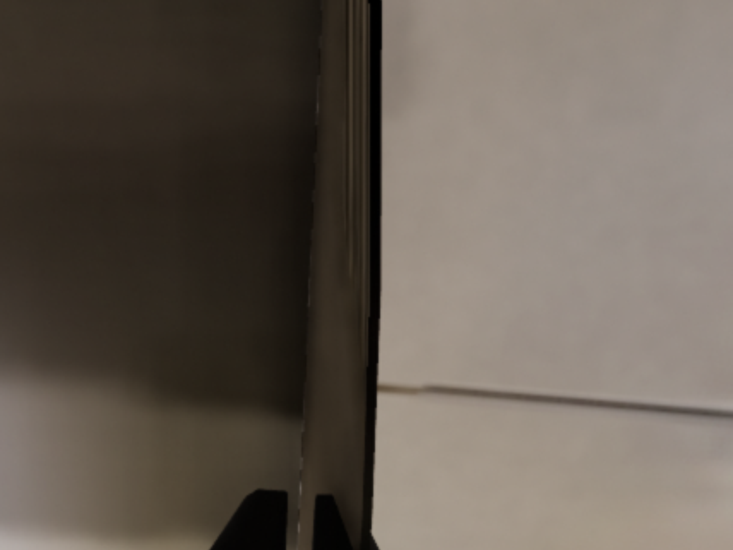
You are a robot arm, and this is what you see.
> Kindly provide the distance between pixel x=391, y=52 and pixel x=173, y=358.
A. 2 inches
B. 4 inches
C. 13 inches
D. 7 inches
D
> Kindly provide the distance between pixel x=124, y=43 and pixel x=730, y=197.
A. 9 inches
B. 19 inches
A
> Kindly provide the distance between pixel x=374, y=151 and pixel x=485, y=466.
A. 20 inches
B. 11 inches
B
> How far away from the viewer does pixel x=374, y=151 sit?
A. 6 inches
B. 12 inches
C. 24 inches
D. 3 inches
D
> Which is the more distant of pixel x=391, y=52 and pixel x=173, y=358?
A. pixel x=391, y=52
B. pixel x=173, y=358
A
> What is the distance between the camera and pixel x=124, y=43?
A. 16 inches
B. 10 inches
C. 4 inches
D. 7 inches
C
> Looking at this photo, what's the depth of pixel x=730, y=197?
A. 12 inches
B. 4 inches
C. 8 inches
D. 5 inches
A
